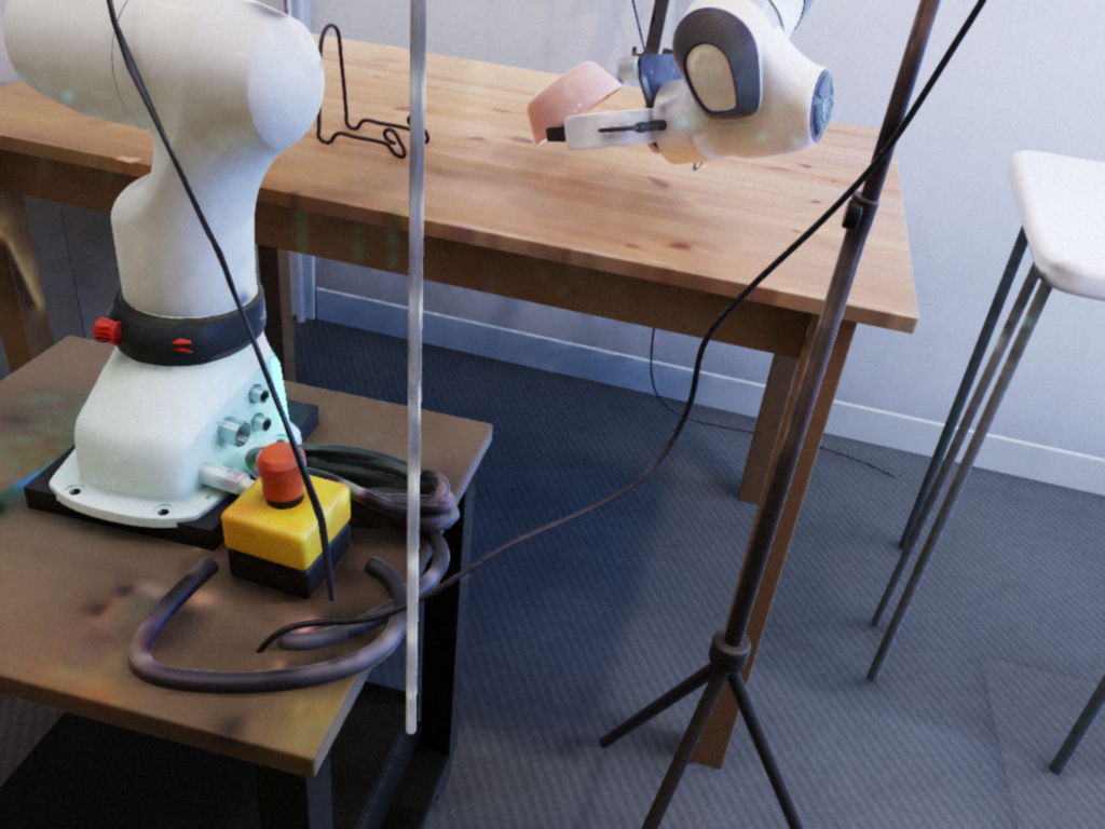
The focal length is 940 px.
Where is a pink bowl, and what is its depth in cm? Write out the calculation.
Position in the image: (551, 105)
Opposite edges: (529, 124), (607, 72)
Size in pixels = √((607 − 529)² + (124 − 72)²) = 94 px
Actual size ≈ 11.2 cm
Depth = focal length × actual size ÷ size in pixels = 940 × 11.2 ÷ 94 = 112.0 cm
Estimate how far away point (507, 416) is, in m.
2.056
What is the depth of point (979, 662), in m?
1.562
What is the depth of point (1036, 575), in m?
1.769
